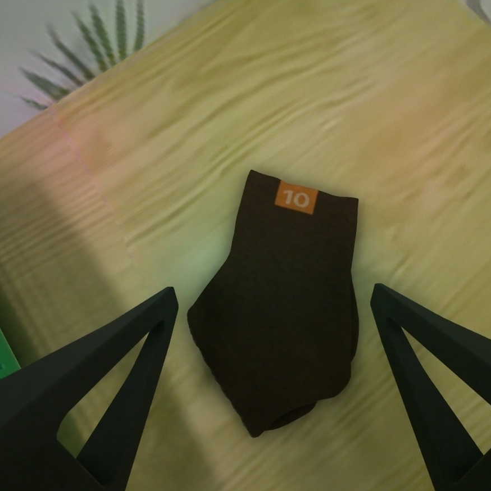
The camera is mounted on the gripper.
how far till the fingertips are even with the brown sock seen at (281, 348)
Measure in centimetres. Tell me briefly. 0.6 centimetres forward.
What move in the plane normal to the approach direction makes the tool tip face the brown sock seen at (281, 348) head-on in centimetres? Reply in plain English. 0.5 centimetres to the right and 4.9 centimetres down, then it's aligned.
if the hand moves 20 centimetres straight ahead, does it still fall short of the spot at (448, 82)
Return a boolean. false
Should the TCP slide left or right to align with the spot at (323, 42)? Tell me briefly. Easy: right.
How much reach is still needed along the approach axis to get level with the spot at (104, 319) in centimetres? Tell me briefly. Estimated 2.3 centimetres.
How far in the gripper's pointing direction does the spot at (323, 42) lie beyond the fingertips in centimetres? Tell me briefly. That'd be 15.8 centimetres.
Move the jaws to point at the spot at (104, 319): how far each way in centimetres? Tell me briefly. Jog 11.2 centimetres to the left and 4.5 centimetres down.
